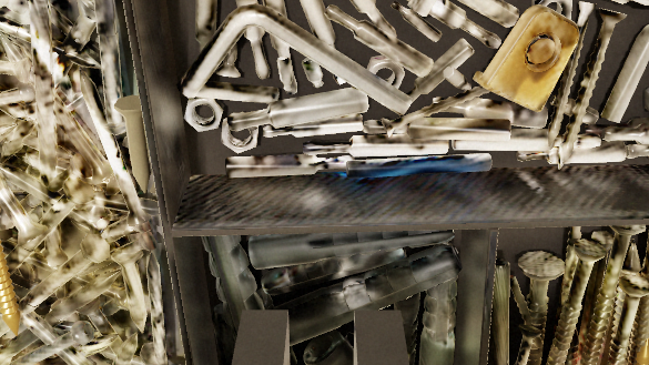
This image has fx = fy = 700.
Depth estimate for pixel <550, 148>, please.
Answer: That's 13.5 centimetres.
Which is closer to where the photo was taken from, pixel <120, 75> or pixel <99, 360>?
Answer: The nearer one is pixel <120, 75>.
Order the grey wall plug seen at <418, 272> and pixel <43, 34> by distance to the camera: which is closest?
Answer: Pixel <43, 34> sits closer.
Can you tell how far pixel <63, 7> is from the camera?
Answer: 12.5 centimetres or so.
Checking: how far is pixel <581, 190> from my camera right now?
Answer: Looks like 13.4 centimetres.
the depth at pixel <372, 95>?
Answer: Depth: 12.8 centimetres.
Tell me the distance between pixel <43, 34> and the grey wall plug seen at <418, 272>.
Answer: Around 8.2 centimetres, point to point.
